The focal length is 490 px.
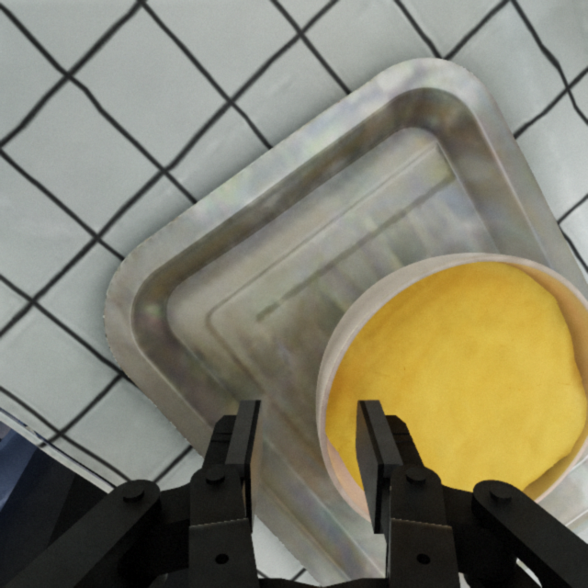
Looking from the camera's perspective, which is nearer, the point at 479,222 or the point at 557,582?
the point at 557,582

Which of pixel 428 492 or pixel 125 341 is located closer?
pixel 428 492

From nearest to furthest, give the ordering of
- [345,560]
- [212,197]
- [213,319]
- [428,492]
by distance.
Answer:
1. [428,492]
2. [212,197]
3. [213,319]
4. [345,560]

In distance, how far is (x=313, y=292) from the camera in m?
0.218

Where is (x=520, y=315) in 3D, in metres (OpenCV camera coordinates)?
(0.090, 0.009, 0.197)

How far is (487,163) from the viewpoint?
0.669 ft

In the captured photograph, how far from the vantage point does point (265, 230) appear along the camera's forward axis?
0.678 feet

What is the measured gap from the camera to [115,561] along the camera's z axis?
10.2 cm

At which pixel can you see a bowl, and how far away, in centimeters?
[413, 273], 16.8 centimeters

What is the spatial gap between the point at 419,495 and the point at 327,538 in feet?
0.480

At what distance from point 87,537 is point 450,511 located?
0.081 meters

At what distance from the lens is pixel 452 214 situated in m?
0.220

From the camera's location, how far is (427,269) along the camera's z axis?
166 mm

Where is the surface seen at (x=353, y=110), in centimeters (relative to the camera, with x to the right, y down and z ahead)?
(2.2, -6.9, 18.6)

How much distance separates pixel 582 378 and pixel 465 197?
8.9 centimetres

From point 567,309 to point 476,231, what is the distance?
0.172 ft

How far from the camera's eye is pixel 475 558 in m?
0.115

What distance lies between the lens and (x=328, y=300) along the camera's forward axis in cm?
22.0
